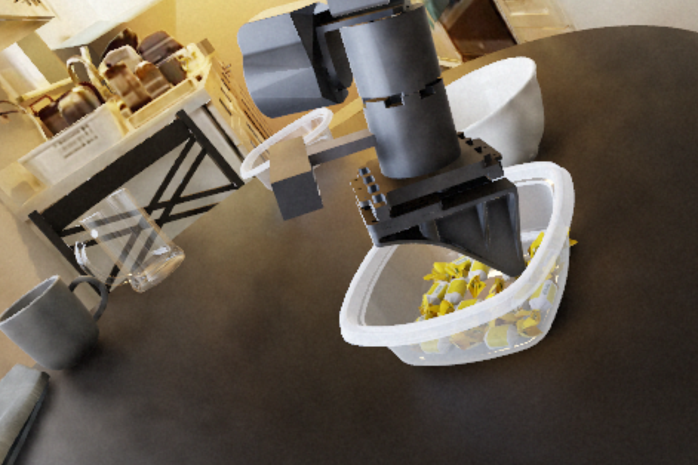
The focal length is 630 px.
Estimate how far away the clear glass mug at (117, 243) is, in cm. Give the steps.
Real size ≈ 15.8 cm
Edge pixels: (88, 211), (155, 284)
Size in the image = √((155 - 88)² + (284 - 211)²) = 99 px
Depth = focal length · real size / size in the image = 630 · 15.8 / 99 = 100.5 cm
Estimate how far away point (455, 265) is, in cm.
51.1
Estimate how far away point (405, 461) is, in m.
0.385
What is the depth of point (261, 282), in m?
0.753
